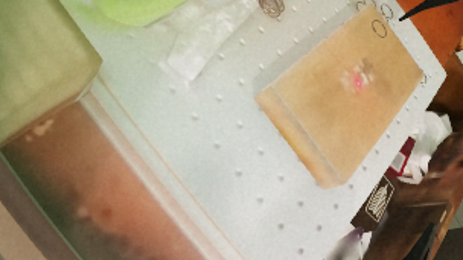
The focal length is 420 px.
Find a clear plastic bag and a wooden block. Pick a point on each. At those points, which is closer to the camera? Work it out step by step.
Clear plastic bag: at (188, 61), depth: about 29.6 cm
Wooden block: at (355, 93), depth: about 34.4 cm
Depths: 29.6 < 34.4
Answer: clear plastic bag
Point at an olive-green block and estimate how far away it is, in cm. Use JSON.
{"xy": [9, 34], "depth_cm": 21.9}
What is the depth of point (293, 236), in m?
0.31
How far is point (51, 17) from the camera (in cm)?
23.5
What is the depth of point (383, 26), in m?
0.39
